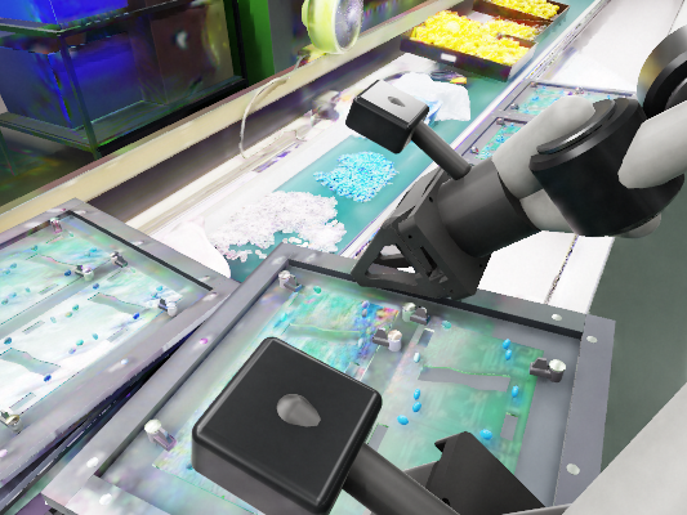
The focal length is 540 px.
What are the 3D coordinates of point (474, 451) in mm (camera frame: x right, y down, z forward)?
(48, 70, 199)

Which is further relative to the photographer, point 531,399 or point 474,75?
point 474,75

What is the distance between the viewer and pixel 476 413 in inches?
12.82

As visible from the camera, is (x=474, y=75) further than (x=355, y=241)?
Yes

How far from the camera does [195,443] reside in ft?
0.466

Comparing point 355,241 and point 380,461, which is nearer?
point 380,461

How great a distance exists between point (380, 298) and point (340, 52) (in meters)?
1.160

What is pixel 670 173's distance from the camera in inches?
10.06

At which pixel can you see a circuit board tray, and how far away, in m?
[53, 323], 0.474 m

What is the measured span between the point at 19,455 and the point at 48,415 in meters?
0.034

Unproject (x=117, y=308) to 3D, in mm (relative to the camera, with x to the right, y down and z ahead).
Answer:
(-210, 47, 496)

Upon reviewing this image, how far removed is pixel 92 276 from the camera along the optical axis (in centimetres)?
52.2

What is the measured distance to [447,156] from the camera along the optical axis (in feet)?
1.140

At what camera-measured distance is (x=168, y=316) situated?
1.611 ft

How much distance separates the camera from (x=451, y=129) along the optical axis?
44.41 inches

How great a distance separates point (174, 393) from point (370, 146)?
2.648 feet

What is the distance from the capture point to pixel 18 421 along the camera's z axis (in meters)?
0.385
